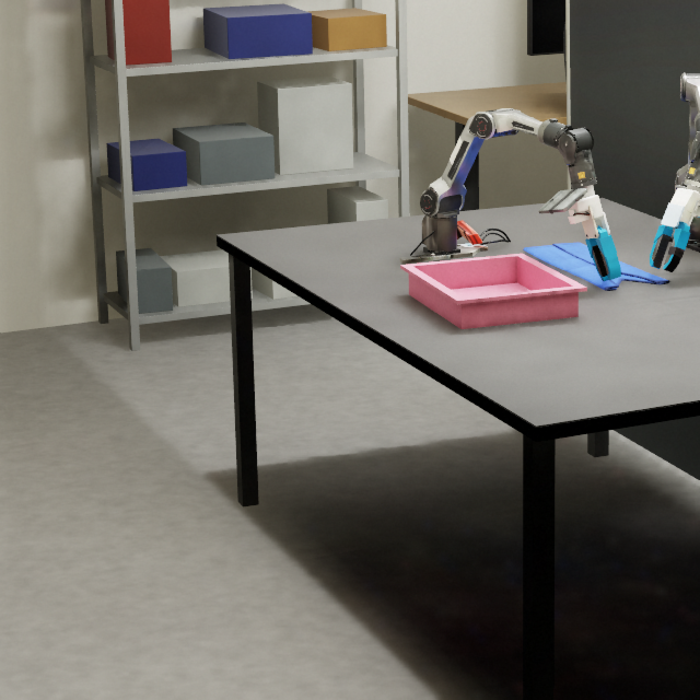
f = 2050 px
Prompt: How much farther away does the point at (x=231, y=429) sit than the point at (x=76, y=604) (feet)?
Response: 4.2 ft.

Prompt: Give me the range from the camera to the point at (x=447, y=692). I need it in feet.
Response: 14.1 ft.

Prompt: Compute the depth of the tub at (x=455, y=286) in camera coordinates. I need it in feet.
Response: 15.3 ft.

Prompt: Which one is closer to the lens, the point at (x=661, y=345) or the point at (x=566, y=529), in this image?
Response: The point at (x=661, y=345).

Prompt: What is the depth value of the folded garment at (x=562, y=257) (feet)?
Response: 16.1 ft.

Prompt: Report the depth value at the point at (x=413, y=314). I need it in feet.
Response: 14.6 ft.

